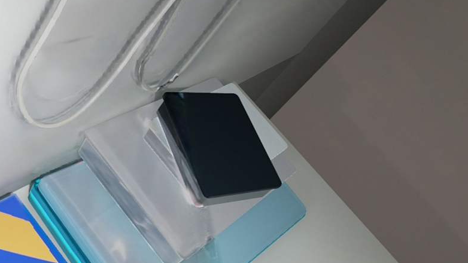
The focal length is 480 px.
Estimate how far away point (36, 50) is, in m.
0.25
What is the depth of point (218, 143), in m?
0.43
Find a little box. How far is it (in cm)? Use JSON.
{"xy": [191, 131], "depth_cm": 42.4}
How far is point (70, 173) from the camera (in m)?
0.44
